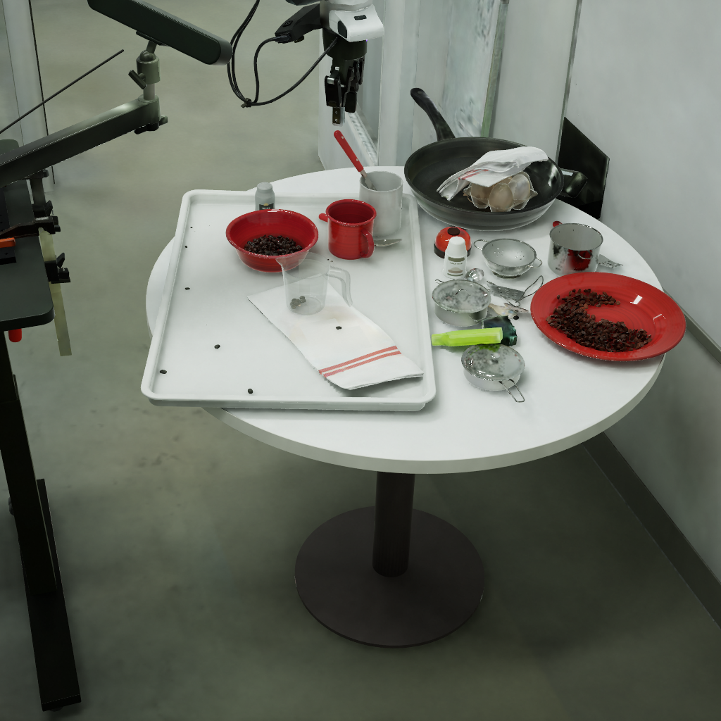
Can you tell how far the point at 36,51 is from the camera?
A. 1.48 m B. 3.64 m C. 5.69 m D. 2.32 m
B
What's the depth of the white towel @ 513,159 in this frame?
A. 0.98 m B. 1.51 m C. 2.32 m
C
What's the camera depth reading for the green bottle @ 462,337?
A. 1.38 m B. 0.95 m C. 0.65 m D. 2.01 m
D
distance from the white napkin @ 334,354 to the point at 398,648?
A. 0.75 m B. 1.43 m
A
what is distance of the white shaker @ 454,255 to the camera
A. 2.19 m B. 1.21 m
A
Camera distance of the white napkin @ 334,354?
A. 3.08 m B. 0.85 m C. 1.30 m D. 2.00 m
D
